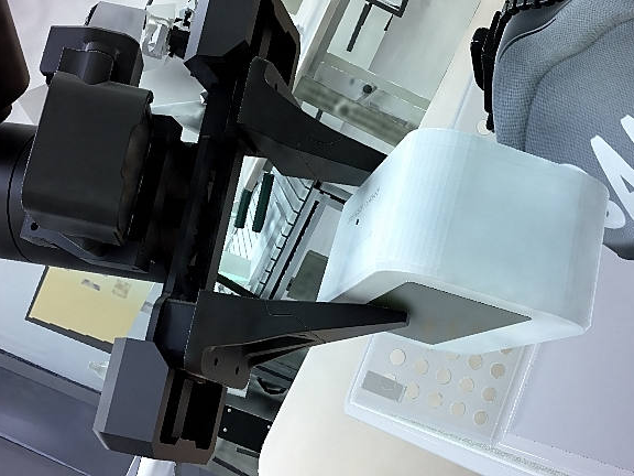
greater camera distance (the point at (181, 450), the point at (305, 99)):
The point at (305, 99).
foreground pick, the white box located at (517, 229) vs the point at (211, 148):
The white box located at (517, 229).
distance between the point at (56, 219) and the white box located at (517, 229):
15 cm.
straight-line distance the point at (82, 60) to the point at (557, 80):
17 cm.
